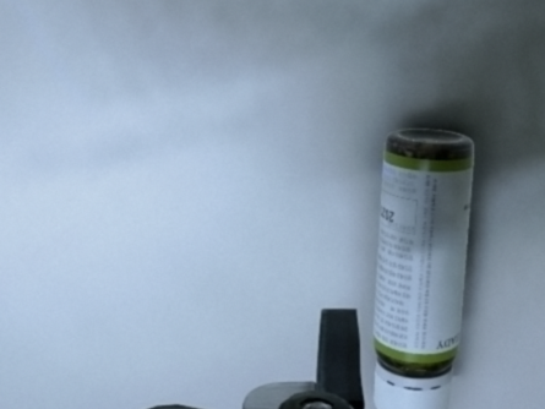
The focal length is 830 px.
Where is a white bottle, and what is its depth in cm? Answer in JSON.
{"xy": [428, 309], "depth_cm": 21.6}
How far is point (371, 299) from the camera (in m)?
0.241
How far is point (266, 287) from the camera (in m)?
0.240
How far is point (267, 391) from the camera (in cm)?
13.5
